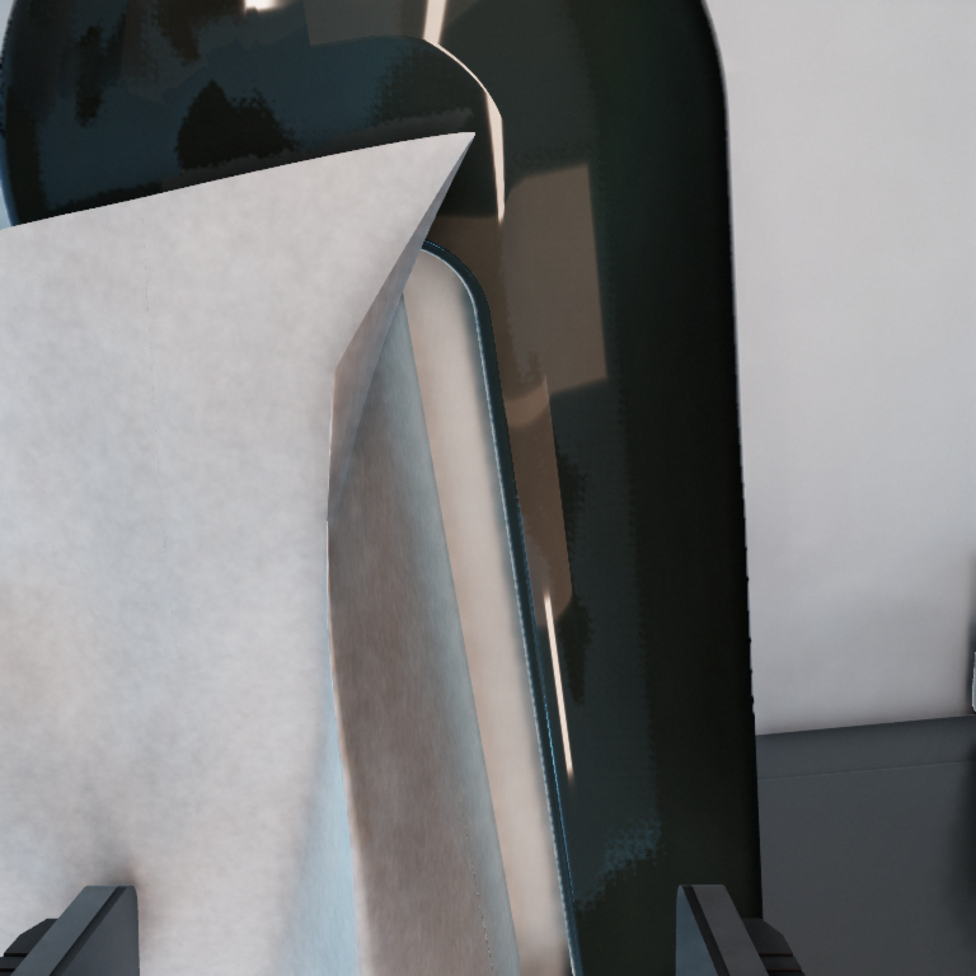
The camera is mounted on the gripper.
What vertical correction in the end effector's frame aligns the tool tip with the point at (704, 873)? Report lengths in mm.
down 10
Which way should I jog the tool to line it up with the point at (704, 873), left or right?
right
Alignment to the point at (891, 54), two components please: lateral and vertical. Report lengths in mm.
right 135 and up 191
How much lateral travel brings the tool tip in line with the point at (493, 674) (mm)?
right 14
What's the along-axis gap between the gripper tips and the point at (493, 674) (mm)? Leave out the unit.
57
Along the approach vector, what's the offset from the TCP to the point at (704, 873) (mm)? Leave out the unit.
41
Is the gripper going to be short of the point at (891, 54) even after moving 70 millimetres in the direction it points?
Yes.
